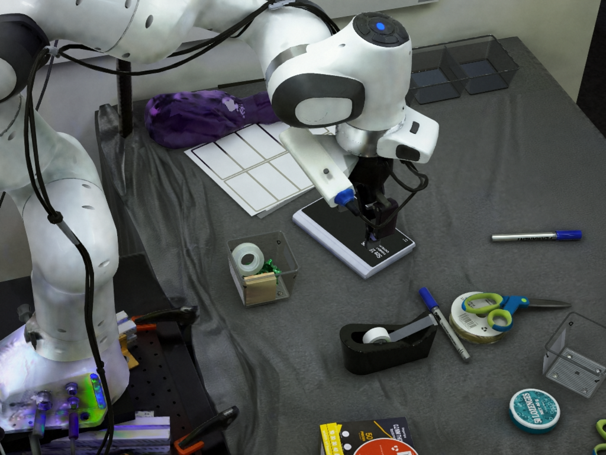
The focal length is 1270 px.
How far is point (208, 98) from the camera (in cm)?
240.6
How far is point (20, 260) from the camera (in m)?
2.669
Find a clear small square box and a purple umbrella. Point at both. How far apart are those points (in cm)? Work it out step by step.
Clear small square box: at (582, 358), depth ≈ 205.5 cm
Purple umbrella: at (171, 117), depth ≈ 236.6 cm
Gap across the image ≈ 81.1 cm
Depth gap = 236.6 - 205.5 = 31.1 cm
Straight-line distance = sqrt(gap across the image^2 + depth gap^2) = sqrt(81.1^2 + 31.1^2) = 86.9 cm
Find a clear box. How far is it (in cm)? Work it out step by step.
Location: (281, 290)
Opposite edges: (257, 234), (271, 302)
Size in pixels = sqrt((271 - 257)^2 + (302 - 234)^2) = 69 px
Physical size ≈ 11.7 cm
Distance = focal length * physical size / size in pixels = 1270 * 11.7 / 69 = 215.3 cm
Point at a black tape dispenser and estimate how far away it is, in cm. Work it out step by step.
Location: (366, 355)
Opposite edges: (341, 352), (434, 336)
Size in pixels = sqrt((434 - 341)^2 + (352 - 336)^2) = 94 px
Physical size ≈ 15.1 cm
Distance = focal length * physical size / size in pixels = 1270 * 15.1 / 94 = 204.0 cm
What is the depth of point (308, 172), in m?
1.605
